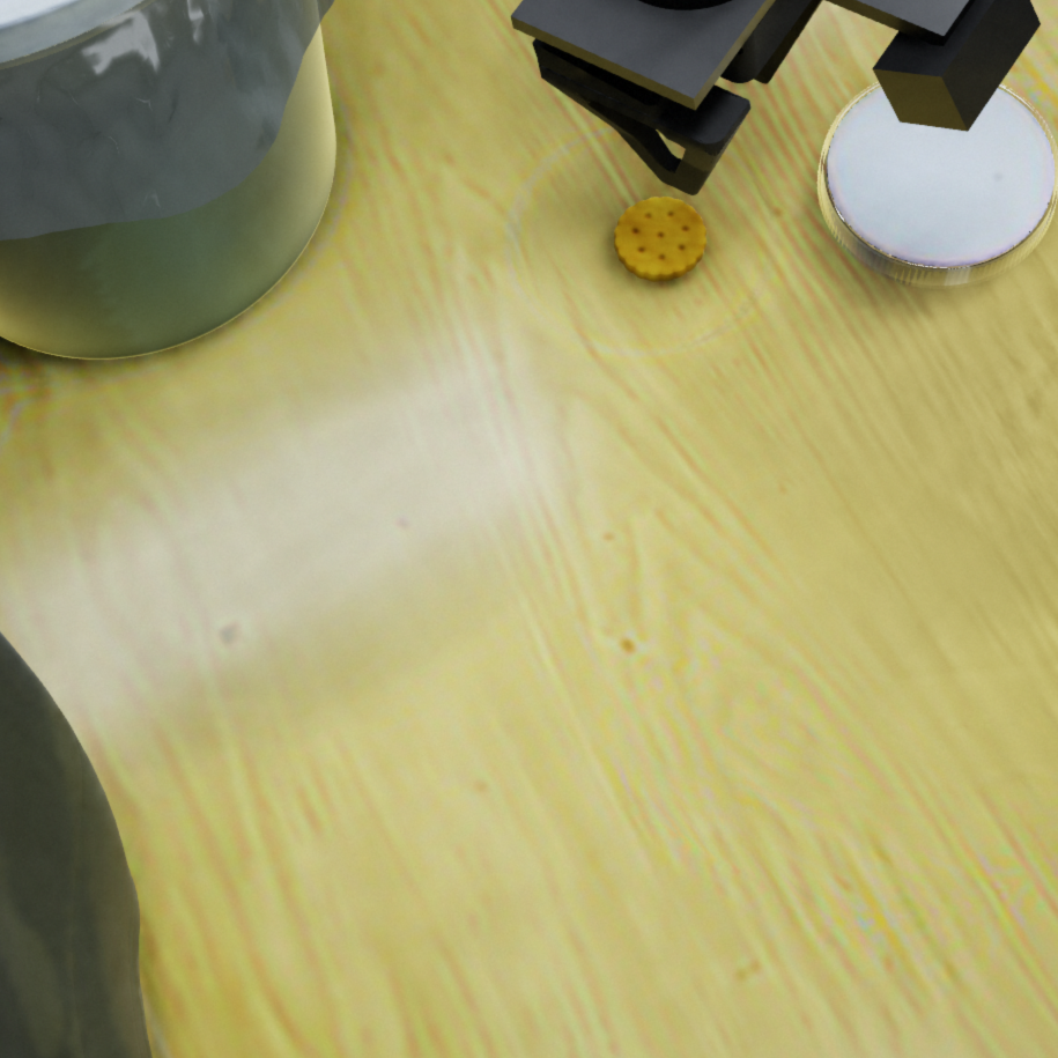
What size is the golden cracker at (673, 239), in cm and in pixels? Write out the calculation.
Real size ≈ 3.4 cm
Opposite edges: (614, 239), (706, 239)
Apparent size = 706 - 614 = 92 px
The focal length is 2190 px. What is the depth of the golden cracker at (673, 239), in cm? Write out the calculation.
Depth = focal length × real size / apparent size = 2190 × 3.4 / 92 = 80.9 cm
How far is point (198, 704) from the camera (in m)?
0.769
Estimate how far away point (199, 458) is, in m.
0.806
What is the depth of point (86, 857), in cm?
62.6
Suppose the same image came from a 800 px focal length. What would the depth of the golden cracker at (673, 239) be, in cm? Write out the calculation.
Depth = focal length × real size / apparent size = 800 × 3.4 / 92 = 29.6 cm
